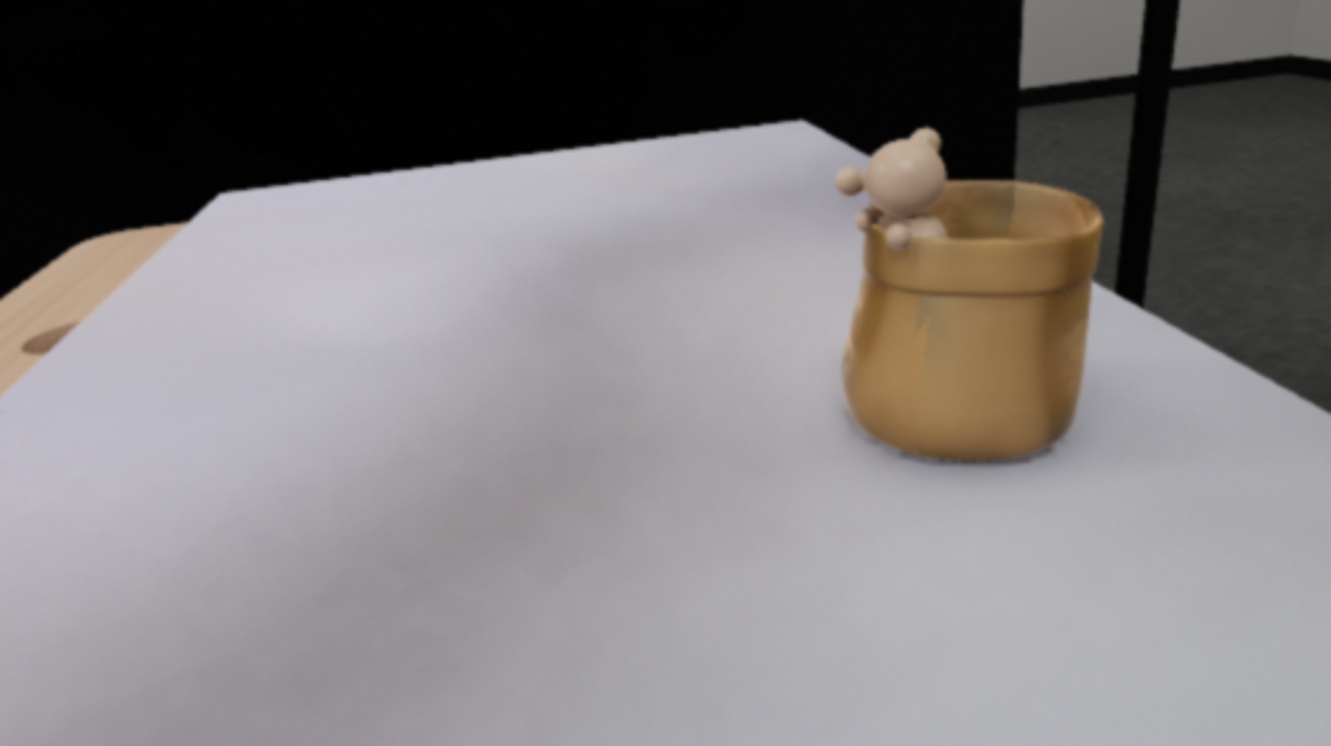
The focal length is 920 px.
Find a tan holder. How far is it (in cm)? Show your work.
Pixel: (969, 302)
Opposite edges: (860, 284), (1088, 314)
Span in pixels = sqrt((1088 - 860)^2 + (314 - 284)^2) = 230 px
Real span ≈ 7.4 cm
Distance = focal length * real span / span in pixels = 920 * 7.4 / 230 = 29.6 cm
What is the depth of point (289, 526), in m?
0.30
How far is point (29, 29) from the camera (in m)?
1.26
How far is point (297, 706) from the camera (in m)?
0.23
